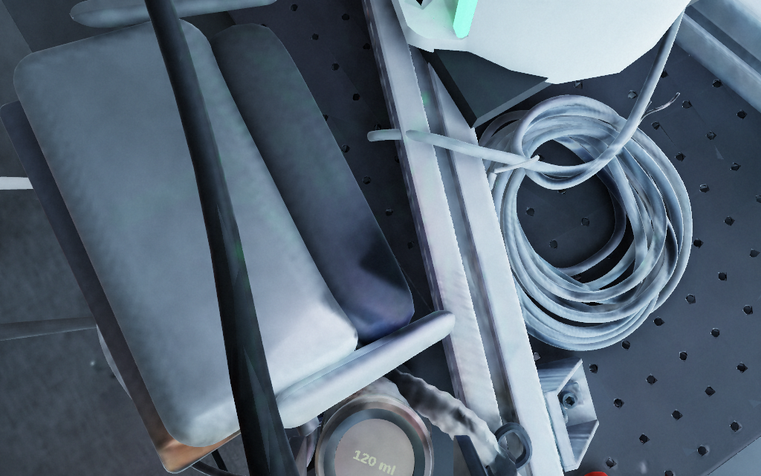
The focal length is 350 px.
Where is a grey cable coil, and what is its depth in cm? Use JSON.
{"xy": [620, 169], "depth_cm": 20.6}
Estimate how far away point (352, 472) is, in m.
0.157
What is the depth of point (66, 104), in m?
0.143
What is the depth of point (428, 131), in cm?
19.2
